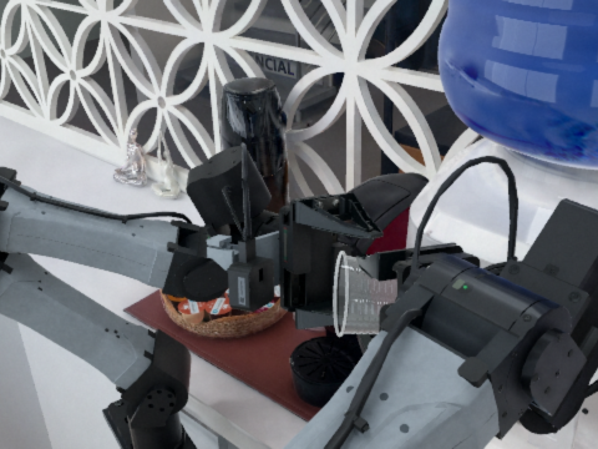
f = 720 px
1. Give the depth of the brown basket at (247, 321) relative to the camera. Use cm. Number only.
110.0
2. How much further from the camera does the white figurine at (173, 192) appear to be than the point at (42, 225) in cm? Number only.
83.4
3. Of the point at (294, 339) and the point at (140, 162), which one is farther from the camera?
point at (140, 162)
4. Tell me the distance from the viewpoint to the silver figurine at (140, 173). Use cm. Number only.
161.9
5. Tell me how far into the scene the point at (162, 414) sits, measured from the camera. Use cm. Number only.
82.7
6. Check whether the distance from the camera to the point at (125, 266) exceeds 140 centimetres. (yes/no)
No.
